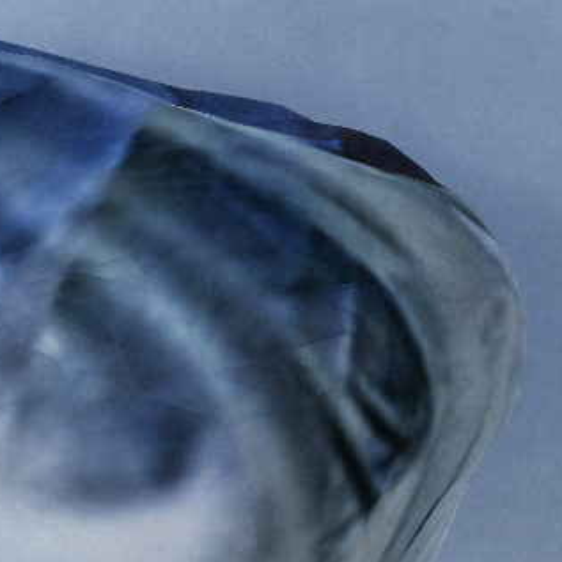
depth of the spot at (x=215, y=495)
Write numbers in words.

fifty-four millimetres

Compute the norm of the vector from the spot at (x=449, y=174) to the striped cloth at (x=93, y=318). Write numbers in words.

one hundred twenty-eight millimetres

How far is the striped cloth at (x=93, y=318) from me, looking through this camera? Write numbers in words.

fifty-nine millimetres

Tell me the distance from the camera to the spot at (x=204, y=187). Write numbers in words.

seventy-one millimetres

